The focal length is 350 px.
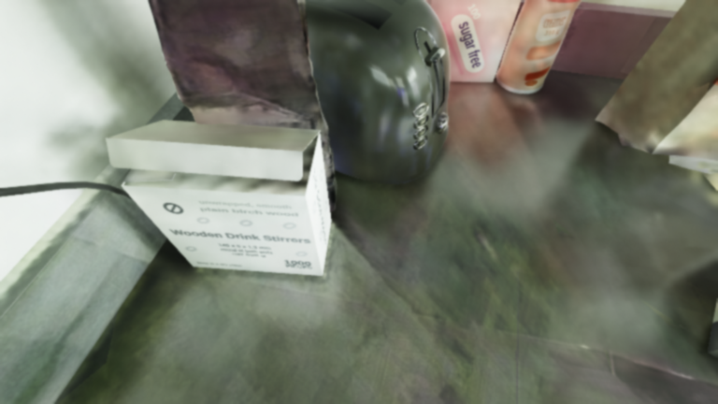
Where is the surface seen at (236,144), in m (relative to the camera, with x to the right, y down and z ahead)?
(-0.086, -0.040, 0.248)

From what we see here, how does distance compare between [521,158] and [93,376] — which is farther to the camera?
[521,158]

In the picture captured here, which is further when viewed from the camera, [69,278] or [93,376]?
[93,376]

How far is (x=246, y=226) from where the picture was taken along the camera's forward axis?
0.304m

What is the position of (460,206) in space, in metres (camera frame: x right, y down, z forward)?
(0.122, 0.005, 0.426)

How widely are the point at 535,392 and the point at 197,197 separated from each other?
32.8 cm

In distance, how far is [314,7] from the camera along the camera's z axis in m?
0.344

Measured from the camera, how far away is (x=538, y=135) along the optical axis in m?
0.497

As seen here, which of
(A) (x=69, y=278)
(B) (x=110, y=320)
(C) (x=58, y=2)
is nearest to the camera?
(C) (x=58, y=2)

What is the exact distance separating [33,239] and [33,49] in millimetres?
146

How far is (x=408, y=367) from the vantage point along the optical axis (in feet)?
1.054

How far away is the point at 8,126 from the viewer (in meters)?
0.252

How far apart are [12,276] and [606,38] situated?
750 mm

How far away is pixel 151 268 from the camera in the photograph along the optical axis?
383 mm

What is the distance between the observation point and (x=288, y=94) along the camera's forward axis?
28.3 centimetres

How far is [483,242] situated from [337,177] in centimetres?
19.4

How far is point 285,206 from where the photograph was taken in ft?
0.899

